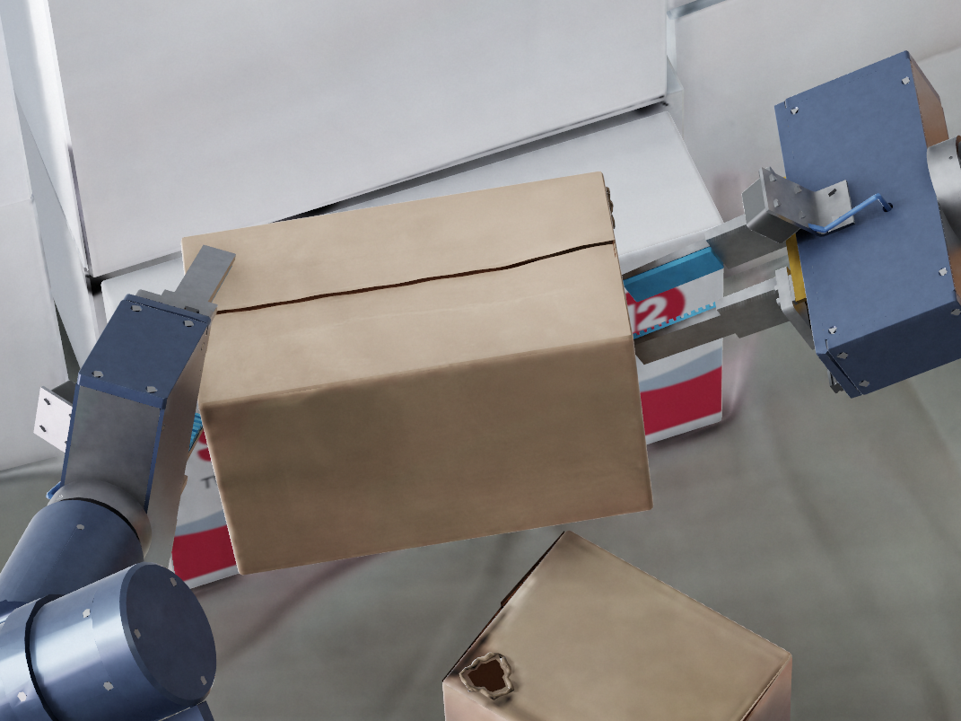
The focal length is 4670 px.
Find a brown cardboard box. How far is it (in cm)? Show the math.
Pixel: (346, 426)
Edges: (198, 408), (633, 339)
Size in pixels = sqrt((633 - 198)**2 + (408 - 339)**2) = 440 px
Physical size ~ 21.2 cm
Depth = focal length * physical size / size in pixels = 4670 * 21.2 / 440 = 225.0 cm
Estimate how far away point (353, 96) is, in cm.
248.8
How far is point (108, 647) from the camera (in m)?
1.98
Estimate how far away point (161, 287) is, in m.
2.52
